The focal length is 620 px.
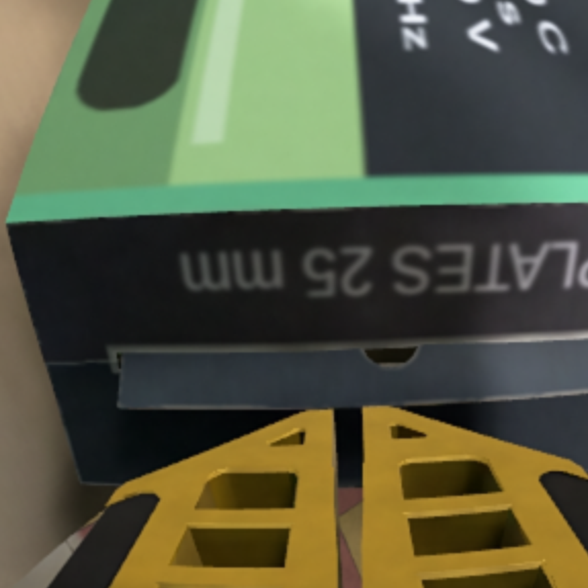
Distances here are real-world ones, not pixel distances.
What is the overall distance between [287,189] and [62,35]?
0.908 ft

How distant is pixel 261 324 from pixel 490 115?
5.3 centimetres

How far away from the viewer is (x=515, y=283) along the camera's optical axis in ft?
0.316

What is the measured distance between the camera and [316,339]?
104 mm

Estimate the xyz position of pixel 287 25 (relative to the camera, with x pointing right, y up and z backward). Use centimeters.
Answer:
(-0.2, 5.3, -11.5)

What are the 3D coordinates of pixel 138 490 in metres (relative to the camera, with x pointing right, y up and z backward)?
(-0.018, -0.023, -0.068)

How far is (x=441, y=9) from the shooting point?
0.115 meters

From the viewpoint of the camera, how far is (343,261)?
3.79 inches

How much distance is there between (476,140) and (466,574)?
71 millimetres

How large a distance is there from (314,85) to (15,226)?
5.7 centimetres

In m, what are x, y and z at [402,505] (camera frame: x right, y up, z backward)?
(0.011, -0.022, -0.061)

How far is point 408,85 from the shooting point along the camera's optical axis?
104 mm

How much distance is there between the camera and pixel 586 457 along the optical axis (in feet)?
0.366

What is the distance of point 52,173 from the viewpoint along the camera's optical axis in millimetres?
100

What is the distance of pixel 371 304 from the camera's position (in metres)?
0.100

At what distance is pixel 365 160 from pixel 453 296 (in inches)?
1.03

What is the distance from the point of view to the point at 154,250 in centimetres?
9.7
